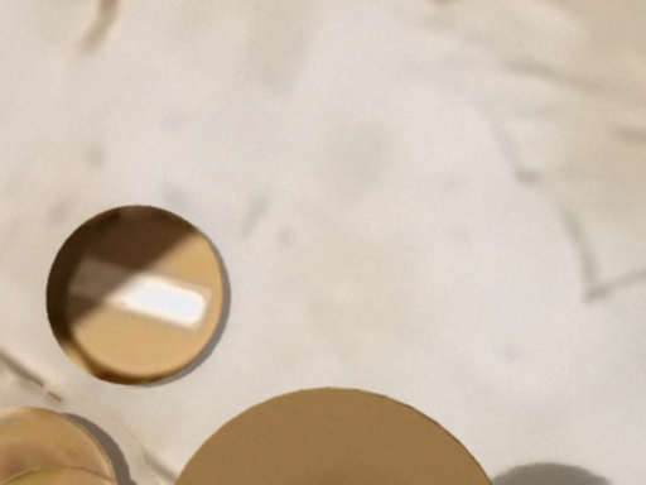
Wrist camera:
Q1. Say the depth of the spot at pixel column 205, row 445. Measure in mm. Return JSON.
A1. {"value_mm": 92}

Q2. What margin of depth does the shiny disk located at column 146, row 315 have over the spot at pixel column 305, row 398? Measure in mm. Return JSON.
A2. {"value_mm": 91}

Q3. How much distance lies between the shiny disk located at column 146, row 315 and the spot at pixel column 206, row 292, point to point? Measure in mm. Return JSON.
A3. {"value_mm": 19}

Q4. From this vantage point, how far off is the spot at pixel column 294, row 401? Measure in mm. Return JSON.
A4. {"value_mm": 92}

